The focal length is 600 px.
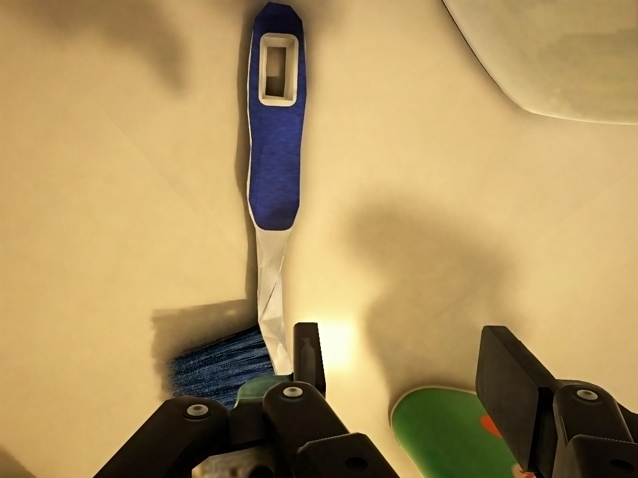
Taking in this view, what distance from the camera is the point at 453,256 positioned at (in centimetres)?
31.8

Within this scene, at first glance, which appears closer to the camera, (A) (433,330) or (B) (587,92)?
(B) (587,92)

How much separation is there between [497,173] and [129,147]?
18.4cm

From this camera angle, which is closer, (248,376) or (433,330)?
(248,376)

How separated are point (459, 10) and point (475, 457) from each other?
20.3 centimetres

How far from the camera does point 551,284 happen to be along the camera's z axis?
0.332 meters

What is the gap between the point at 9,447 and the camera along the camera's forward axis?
0.994ft

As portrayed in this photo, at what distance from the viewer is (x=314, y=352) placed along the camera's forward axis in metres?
0.142

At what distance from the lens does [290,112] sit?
26.8 cm

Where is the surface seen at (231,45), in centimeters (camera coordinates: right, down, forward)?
(-4.0, -8.9, 27.6)

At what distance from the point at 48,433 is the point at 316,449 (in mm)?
260

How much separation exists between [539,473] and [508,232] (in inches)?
7.83

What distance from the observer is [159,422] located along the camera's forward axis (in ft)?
0.354

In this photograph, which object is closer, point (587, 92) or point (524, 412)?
point (524, 412)

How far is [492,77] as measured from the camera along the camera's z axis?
0.959 feet

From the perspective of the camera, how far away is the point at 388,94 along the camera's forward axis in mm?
293

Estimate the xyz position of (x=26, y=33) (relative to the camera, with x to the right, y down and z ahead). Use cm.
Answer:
(-12.8, -9.0, 26.1)
